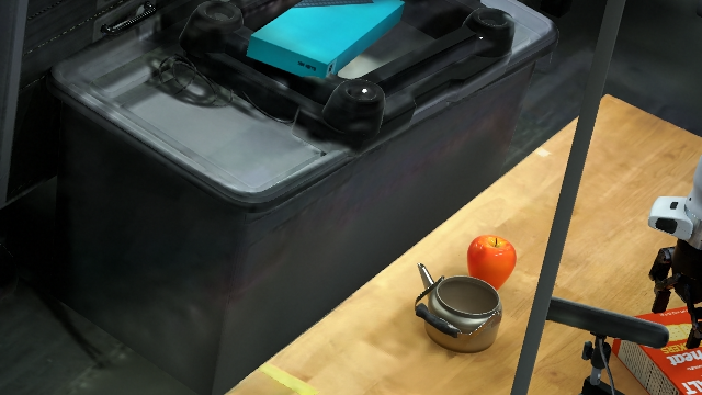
Input: Depth of the metal kettle at (461,306) from the viewer? Write numbers in words.
Output: fourteen feet
Input: Checking: how far is the surface at (452,272) from my camera right now? Write numbers in words.
Output: fourteen feet
Input: I'm wondering how far the metal kettle at (461,306) is from the surface at (642,185). Write numbers in words.
Output: two feet
Input: Range to the red apple at (498,254)? Write numbers in words.
Output: fourteen feet
Input: Find the distance between the surface at (326,327) and the camera. Write numbers in words.
Output: fourteen feet
Input: The surface at (642,185) or the surface at (695,218): which one is nearer the camera?
Output: the surface at (695,218)
Input: is the surface at (543,357) further away than 31 feet from cam
Output: no
Input: Is the surface at (647,349) nearer than 6.5 feet to the camera or not?
Output: no
